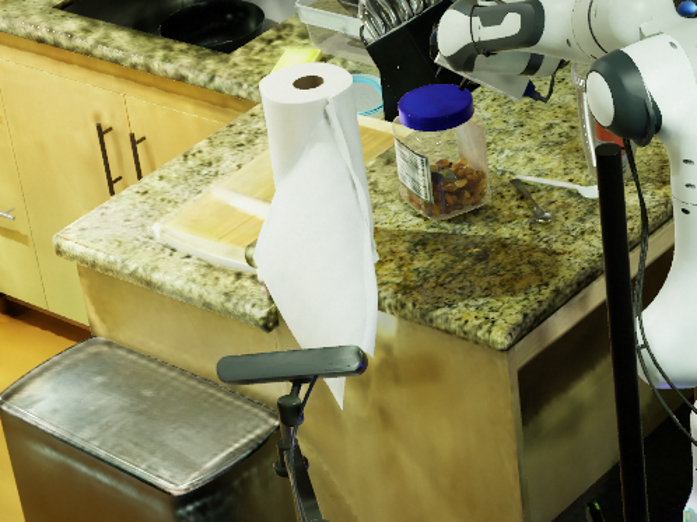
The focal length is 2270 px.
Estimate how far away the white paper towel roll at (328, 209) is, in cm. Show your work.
Actual span ~ 15.4 cm
Opposite edges: (268, 208), (372, 211)
Span in the image = sqrt((372 - 268)**2 + (211 - 208)**2) = 104 px
Distance = focal length * actual span / span in the image = 2270 * 15.4 / 104 = 336.1 cm
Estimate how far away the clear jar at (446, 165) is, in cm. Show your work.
Actual span ~ 14.3 cm
Opposite edges: (397, 170), (488, 161)
Span in the image = sqrt((488 - 397)**2 + (170 - 161)**2) = 91 px
Distance = focal length * actual span / span in the image = 2270 * 14.3 / 91 = 356.7 cm
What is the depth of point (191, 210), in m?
3.81
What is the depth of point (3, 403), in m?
3.80
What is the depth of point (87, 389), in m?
3.79
